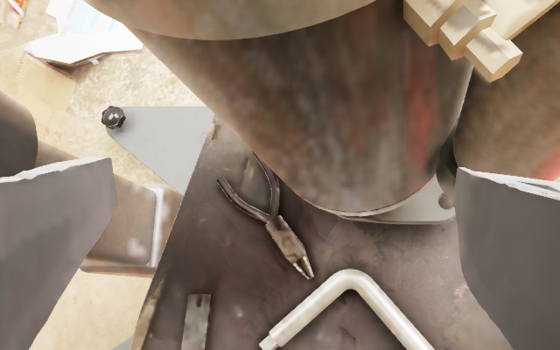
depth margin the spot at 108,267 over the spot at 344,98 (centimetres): 48.0
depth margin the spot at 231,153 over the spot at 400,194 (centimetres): 19.6
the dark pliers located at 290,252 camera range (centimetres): 43.9
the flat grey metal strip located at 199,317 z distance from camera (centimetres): 45.0
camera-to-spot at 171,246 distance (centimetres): 47.8
